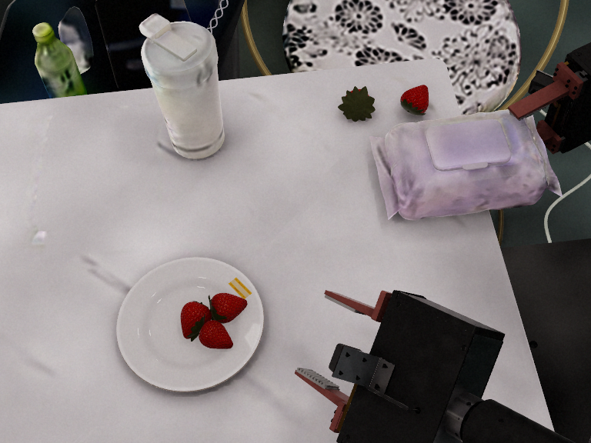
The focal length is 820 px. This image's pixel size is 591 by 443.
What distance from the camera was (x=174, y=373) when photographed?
2.733 feet

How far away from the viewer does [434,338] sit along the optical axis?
65.2 centimetres

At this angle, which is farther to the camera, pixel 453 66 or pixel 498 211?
pixel 498 211

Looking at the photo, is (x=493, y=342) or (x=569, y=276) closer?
(x=493, y=342)

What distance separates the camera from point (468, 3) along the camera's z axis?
1.486 meters

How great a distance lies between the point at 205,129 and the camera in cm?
95.3

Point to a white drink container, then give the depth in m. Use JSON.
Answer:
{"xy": [200, 105], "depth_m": 0.915}

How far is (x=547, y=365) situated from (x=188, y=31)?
783 millimetres

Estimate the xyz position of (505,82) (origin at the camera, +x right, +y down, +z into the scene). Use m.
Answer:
(0.357, -0.236, 1.405)

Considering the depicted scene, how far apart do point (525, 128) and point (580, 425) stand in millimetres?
538

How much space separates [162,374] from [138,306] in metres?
0.085

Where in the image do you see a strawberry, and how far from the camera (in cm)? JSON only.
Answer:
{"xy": [413, 102], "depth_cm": 99.6}

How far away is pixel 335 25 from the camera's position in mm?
1473

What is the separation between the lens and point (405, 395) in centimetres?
65.8

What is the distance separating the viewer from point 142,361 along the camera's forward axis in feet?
2.757

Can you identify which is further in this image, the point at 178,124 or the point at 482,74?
the point at 482,74

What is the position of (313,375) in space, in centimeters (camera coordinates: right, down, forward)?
(1.6, 14.2, 75.3)

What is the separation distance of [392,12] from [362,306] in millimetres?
872

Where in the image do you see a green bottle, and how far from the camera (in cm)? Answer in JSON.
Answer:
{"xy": [65, 81], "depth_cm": 135.3}

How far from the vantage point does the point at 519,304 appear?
1357mm
